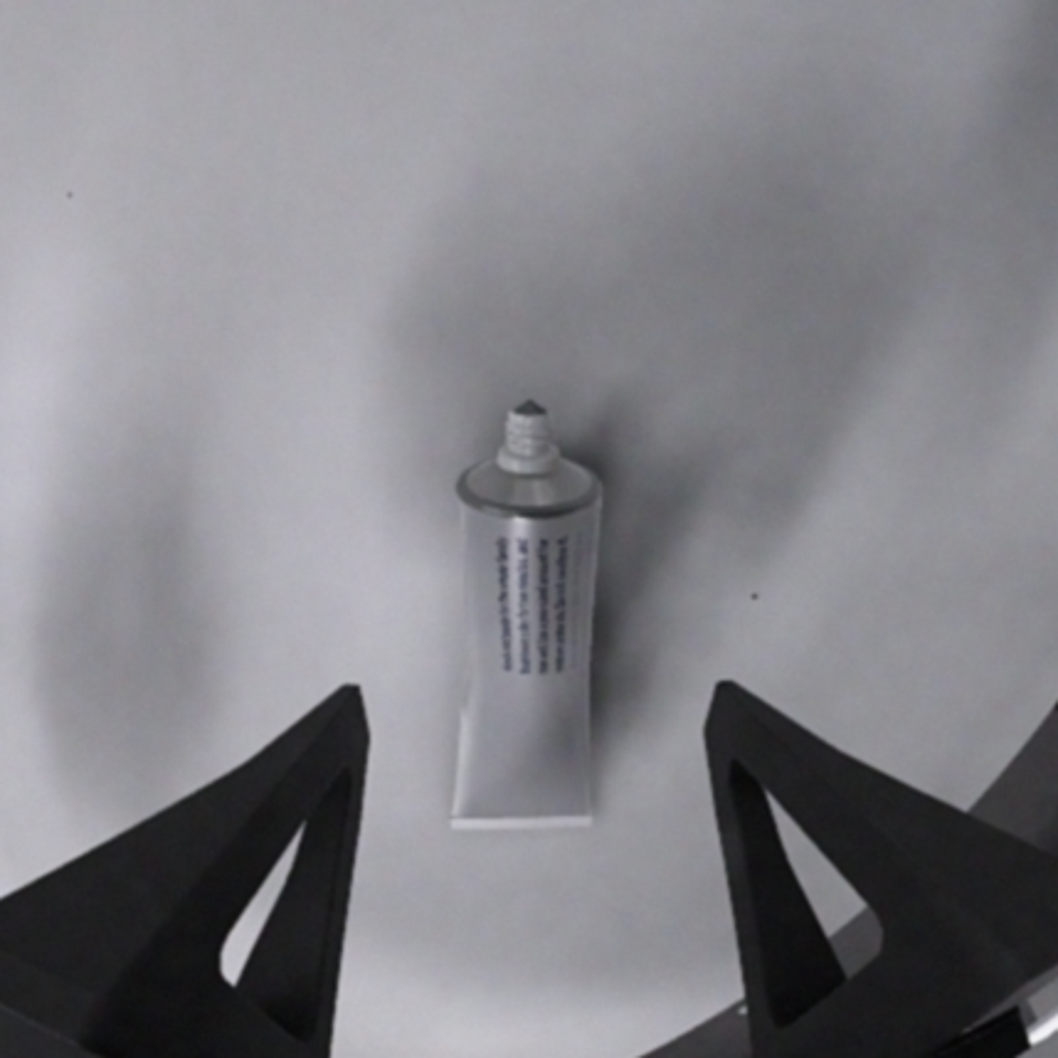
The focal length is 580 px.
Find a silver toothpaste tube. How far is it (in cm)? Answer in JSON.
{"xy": [531, 728], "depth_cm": 15.7}
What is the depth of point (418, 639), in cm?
17.4
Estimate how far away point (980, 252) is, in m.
0.123
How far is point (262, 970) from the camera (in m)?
0.069
